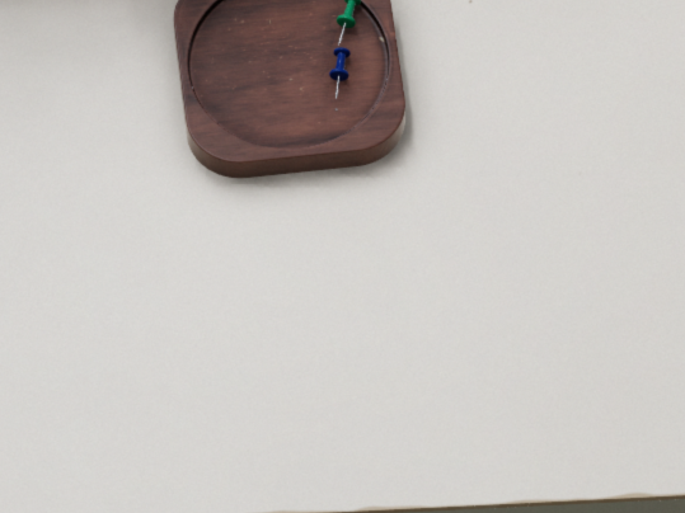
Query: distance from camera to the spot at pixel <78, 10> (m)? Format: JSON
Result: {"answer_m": 2.45}
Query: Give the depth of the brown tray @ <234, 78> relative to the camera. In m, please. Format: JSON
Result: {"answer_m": 2.43}
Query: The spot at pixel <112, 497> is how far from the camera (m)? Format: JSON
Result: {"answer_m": 2.35}
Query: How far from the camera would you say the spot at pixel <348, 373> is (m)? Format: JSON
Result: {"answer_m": 2.37}
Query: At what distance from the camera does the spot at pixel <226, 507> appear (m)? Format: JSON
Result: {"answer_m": 2.35}
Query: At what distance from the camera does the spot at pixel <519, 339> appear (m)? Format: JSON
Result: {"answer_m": 2.38}
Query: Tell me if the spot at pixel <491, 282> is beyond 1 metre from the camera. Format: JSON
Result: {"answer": true}
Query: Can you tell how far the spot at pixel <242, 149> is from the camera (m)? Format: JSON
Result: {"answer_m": 2.41}
